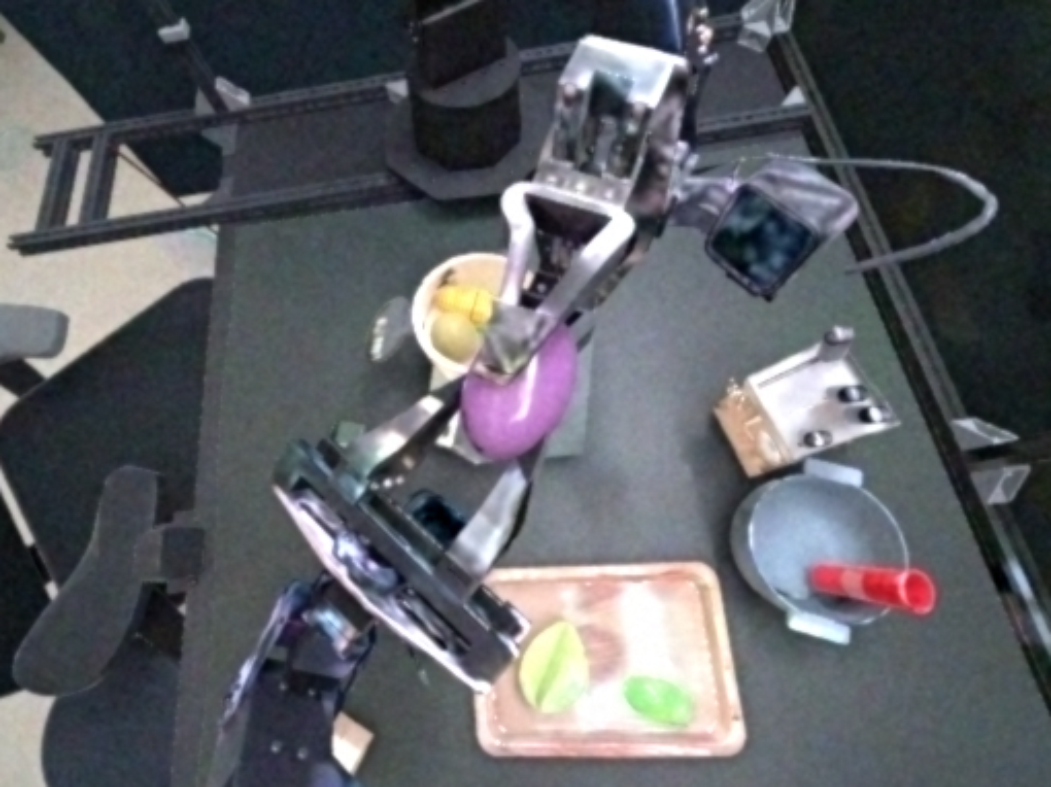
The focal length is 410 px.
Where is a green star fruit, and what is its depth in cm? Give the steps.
Pixel: (565, 674)
Edges: (521, 667), (587, 667)
Apparent span = 587 - 521 = 66 px
Actual span ≈ 5.4 cm
Distance = focal length × actual span / apparent span = 410 × 5.4 / 66 = 33.5 cm
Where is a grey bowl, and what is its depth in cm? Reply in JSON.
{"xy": [841, 530], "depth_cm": 37.6}
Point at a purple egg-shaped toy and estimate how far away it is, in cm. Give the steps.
Pixel: (524, 411)
Edges: (462, 414), (576, 380)
Apparent span = √((576 - 462)² + (414 - 380)²) = 119 px
Actual span ≈ 5.2 cm
Distance = focal length × actual span / apparent span = 410 × 5.2 / 119 = 17.9 cm
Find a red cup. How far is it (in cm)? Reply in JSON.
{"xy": [887, 582], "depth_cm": 30.4}
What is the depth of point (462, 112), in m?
0.429
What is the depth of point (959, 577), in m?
0.366
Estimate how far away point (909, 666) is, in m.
0.352
